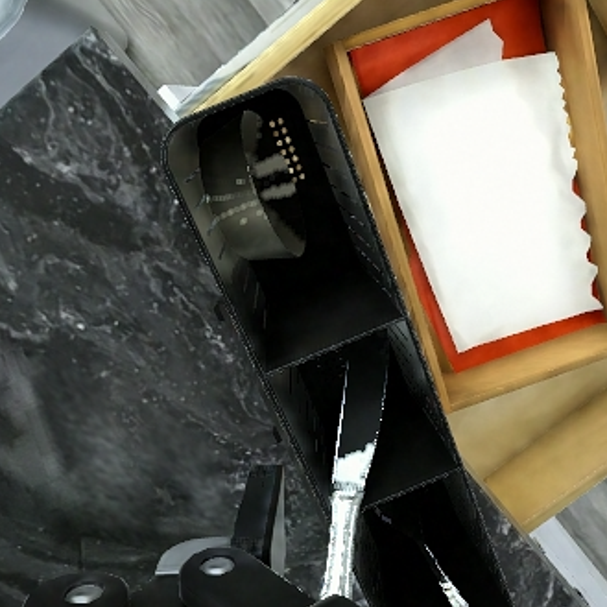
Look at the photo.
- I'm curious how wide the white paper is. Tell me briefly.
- Probably around 128 mm.
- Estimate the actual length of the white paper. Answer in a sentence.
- It comes to about 217 mm.
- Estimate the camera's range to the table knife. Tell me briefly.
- Roughly 325 mm.
